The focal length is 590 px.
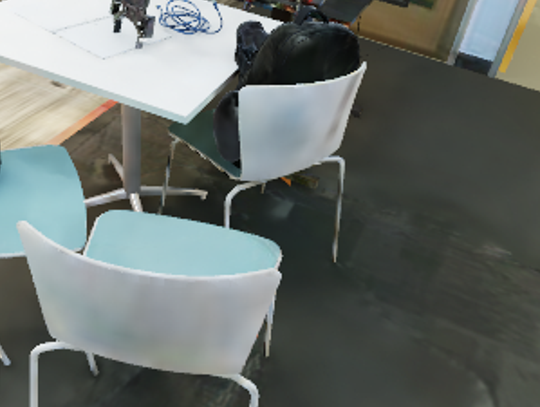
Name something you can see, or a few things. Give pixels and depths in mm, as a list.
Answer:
- notebook [91,24]: 1756 mm
- chair [212,302]: 977 mm

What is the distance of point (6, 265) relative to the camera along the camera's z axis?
192.7 centimetres

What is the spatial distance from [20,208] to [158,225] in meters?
0.34

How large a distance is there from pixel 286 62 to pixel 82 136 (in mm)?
1379

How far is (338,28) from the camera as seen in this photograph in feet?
5.12

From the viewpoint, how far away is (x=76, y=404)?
1566mm

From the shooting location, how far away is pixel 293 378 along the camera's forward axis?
1.74 m

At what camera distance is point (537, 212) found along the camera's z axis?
2.67 meters

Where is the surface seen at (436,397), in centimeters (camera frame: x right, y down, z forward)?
(50.8, 59.1, 176.7)

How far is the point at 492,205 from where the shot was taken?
8.728ft

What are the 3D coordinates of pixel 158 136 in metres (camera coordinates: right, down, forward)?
(-0.508, -0.301, 2.684)

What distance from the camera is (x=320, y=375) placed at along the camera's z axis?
1765 mm

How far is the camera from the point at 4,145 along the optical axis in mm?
2449

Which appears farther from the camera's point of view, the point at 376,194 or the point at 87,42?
the point at 376,194

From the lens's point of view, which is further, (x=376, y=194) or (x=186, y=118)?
(x=376, y=194)

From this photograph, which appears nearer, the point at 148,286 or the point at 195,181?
the point at 148,286

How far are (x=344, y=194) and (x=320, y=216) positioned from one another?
0.21m

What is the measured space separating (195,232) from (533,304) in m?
1.38
